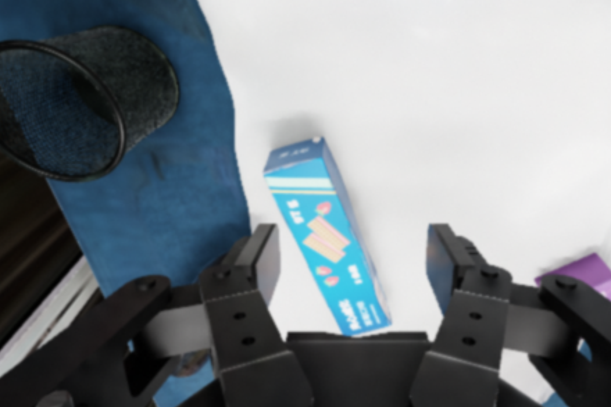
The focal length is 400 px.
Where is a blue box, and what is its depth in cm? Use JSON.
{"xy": [345, 274], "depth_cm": 37.8}
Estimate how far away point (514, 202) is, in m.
0.382
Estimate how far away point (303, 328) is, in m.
0.483
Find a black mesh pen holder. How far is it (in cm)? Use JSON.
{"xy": [90, 77], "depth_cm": 23.0}
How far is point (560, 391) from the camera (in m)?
0.100
